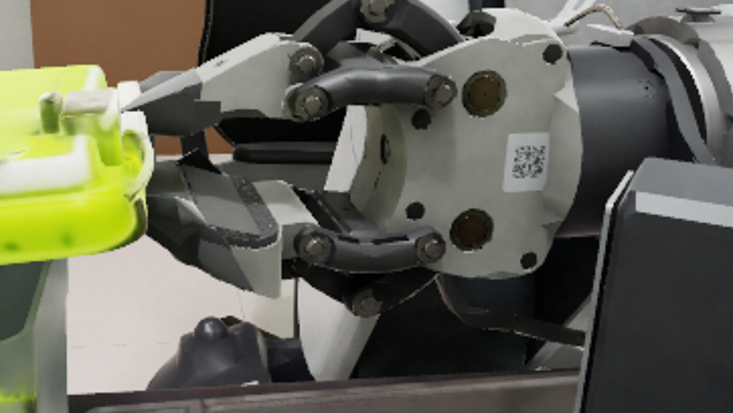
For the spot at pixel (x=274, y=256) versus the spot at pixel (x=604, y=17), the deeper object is the spot at pixel (x=604, y=17).
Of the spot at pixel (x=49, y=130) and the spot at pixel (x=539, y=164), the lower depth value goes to the spot at pixel (x=49, y=130).
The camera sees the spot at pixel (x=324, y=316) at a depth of 78.3 centimeters.
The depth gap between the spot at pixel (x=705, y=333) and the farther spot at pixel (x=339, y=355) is 62.2 centimeters.
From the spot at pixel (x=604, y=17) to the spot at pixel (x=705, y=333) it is 32.2 centimeters.
